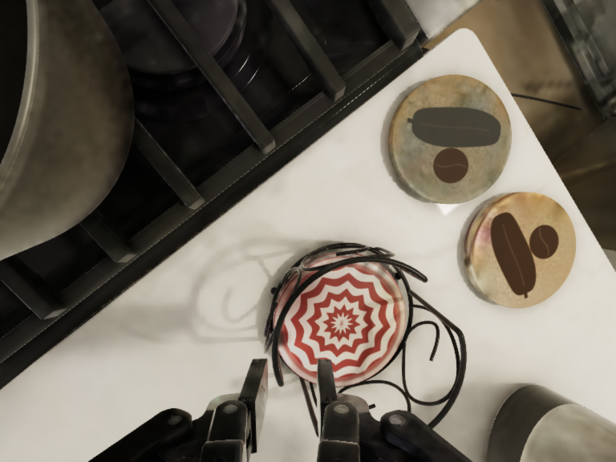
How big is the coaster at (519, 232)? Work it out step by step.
Physical size ≈ 9.7 cm
Edges: (519, 191), (519, 307)
Size in pixels = 307 - 191 = 116 px
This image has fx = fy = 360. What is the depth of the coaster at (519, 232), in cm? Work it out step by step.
Distance = focal length × physical size / size in pixels = 360 × 9.7 / 116 = 30.1 cm
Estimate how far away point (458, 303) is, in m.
0.303
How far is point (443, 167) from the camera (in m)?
0.276
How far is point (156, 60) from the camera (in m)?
0.238
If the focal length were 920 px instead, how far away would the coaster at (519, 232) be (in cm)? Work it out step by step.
Distance = focal length × physical size / size in pixels = 920 × 9.7 / 116 = 76.9 cm
